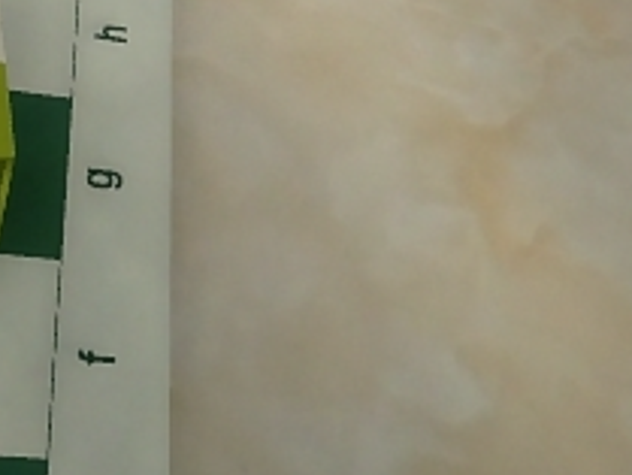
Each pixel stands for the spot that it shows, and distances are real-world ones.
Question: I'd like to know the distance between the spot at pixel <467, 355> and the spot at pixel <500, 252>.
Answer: Around 1.1 inches

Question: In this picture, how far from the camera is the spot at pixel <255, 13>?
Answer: Around 10.2 inches

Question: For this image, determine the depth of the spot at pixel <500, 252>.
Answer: Around 9.8 inches

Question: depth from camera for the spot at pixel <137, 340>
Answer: Around 8.2 inches

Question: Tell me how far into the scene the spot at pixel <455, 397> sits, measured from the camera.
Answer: Around 9.0 inches

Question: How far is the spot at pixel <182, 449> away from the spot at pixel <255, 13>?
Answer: Around 4.1 inches

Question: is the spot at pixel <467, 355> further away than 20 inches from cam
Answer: Nope

